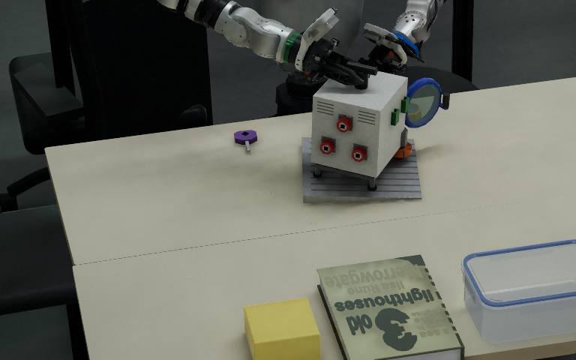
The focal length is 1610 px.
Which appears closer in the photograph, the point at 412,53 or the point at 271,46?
the point at 271,46

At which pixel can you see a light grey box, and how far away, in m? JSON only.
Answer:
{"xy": [374, 121], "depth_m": 2.646}

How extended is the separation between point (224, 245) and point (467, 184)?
1.451 ft

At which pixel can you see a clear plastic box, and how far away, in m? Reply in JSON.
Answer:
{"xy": [538, 274], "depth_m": 2.381}

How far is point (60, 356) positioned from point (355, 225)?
3.974ft

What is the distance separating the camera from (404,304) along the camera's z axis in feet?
7.857

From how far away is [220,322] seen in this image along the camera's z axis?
243.1cm

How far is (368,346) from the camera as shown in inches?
90.96

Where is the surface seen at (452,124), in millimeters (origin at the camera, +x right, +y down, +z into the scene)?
(299, -100, 2921)

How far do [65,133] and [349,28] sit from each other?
3.272ft

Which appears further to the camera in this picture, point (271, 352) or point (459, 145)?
point (459, 145)

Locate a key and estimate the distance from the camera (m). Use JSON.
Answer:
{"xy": [245, 139], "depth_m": 2.880}

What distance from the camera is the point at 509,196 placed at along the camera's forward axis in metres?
2.704

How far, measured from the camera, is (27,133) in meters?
3.768

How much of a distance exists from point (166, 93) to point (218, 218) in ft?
3.730

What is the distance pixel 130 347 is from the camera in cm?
238.5

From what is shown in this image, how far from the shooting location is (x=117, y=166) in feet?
9.311

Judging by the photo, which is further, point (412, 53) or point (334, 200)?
point (412, 53)

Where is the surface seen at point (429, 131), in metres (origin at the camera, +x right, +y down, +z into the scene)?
(0.255, -0.087, 2.903)

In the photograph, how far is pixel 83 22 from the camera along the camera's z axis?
350.9 centimetres
